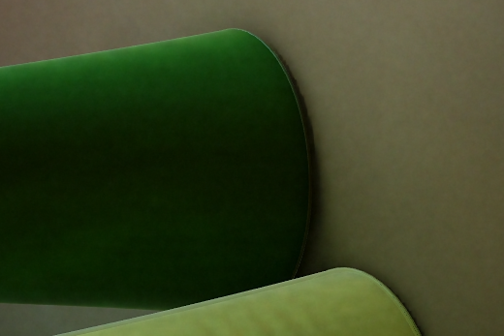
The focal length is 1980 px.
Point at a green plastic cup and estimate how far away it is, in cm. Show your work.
Location: (14, 204)
Edge pixels: (84, 54), (125, 308)
Apparent size = √((125 - 84)² + (308 - 54)²) = 257 px
Real size ≈ 6.5 cm
Distance = focal length × real size / apparent size = 1980 × 6.5 / 257 = 50.1 cm
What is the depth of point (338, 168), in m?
0.483
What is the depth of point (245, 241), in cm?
48.9
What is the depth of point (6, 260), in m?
0.469
